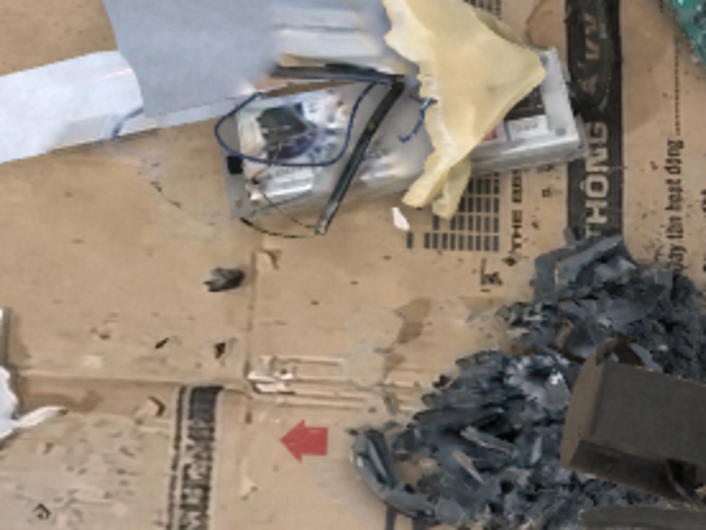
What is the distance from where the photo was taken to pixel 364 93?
94.1 centimetres

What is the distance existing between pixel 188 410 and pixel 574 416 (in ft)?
1.029

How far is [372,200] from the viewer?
968 mm

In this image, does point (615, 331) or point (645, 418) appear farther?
point (615, 331)

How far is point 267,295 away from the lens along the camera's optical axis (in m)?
0.949

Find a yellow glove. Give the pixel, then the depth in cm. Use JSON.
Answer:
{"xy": [471, 83], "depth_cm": 91.6}

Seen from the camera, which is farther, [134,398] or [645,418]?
[134,398]

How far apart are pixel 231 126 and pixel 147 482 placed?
247 millimetres

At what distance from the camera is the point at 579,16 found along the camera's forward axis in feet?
3.299

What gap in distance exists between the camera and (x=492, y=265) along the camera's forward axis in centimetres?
95.8

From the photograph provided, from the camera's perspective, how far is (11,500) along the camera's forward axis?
2.991 ft

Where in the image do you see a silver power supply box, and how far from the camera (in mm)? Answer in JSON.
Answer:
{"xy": [530, 121], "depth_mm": 947}

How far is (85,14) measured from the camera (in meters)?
1.000

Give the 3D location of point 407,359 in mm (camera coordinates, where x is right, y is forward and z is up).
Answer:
(36, 940, -62)

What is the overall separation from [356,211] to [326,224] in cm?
5.3

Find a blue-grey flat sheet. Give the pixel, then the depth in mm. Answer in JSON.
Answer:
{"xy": [262, 34], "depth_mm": 927}

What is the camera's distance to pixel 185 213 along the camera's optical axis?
37.91 inches

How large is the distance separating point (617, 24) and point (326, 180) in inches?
9.57

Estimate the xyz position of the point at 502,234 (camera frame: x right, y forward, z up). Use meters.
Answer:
(0.100, 0.963, 0.021)
